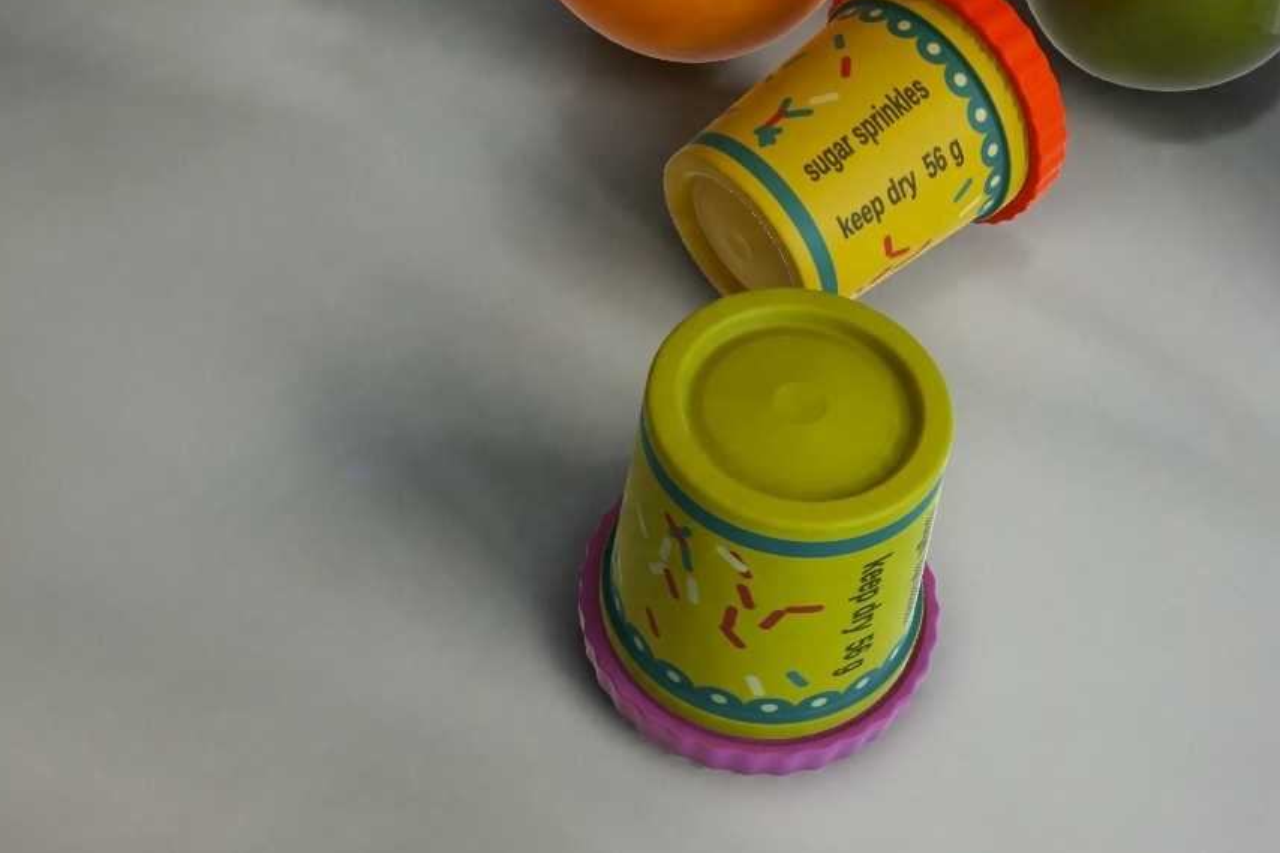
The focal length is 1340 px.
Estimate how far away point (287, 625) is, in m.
0.195
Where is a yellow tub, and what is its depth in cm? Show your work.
Position in the image: (931, 119)
Endpoints: (772, 71), (923, 253)
Apparent span = √((923 - 772)² + (253 - 71)²) = 236 px
True span ≈ 4.0 cm
Depth = focal length × true span / apparent span = 1340 × 4.0 / 236 = 22.7 cm
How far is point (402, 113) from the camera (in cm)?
26.3
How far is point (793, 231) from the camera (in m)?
0.210
